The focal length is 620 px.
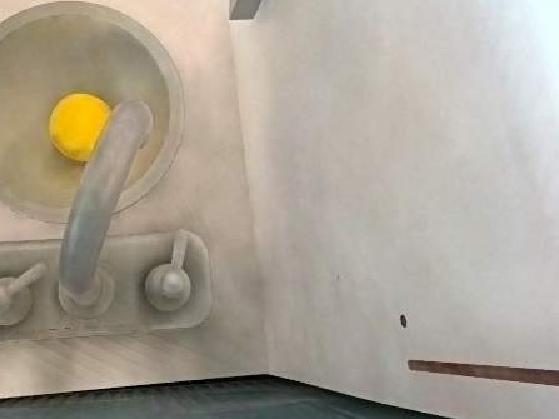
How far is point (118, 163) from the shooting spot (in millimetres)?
248

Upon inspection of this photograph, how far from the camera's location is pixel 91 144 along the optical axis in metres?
0.41

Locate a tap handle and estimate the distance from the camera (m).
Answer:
(173,278), 0.347 m

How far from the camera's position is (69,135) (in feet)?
1.35

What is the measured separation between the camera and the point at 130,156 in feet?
0.83

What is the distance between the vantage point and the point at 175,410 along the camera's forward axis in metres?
0.33

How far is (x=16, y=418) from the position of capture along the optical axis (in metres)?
0.32

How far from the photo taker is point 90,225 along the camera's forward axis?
0.25 metres
